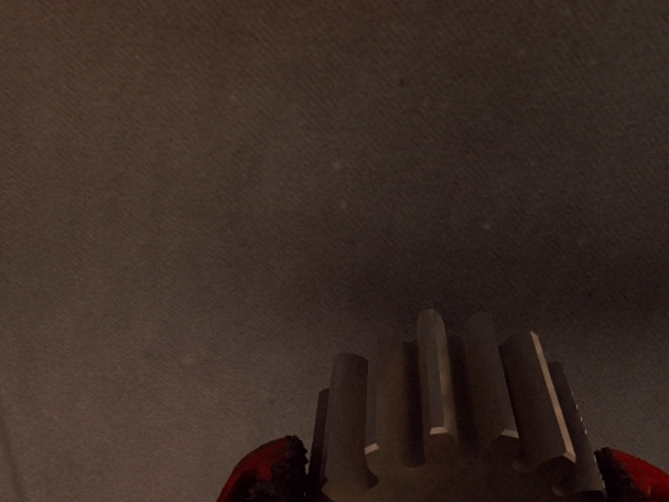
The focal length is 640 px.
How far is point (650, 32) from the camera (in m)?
0.12
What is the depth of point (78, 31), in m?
0.12
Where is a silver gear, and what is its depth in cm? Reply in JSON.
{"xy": [428, 450], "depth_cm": 7.9}
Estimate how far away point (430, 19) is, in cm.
12.1
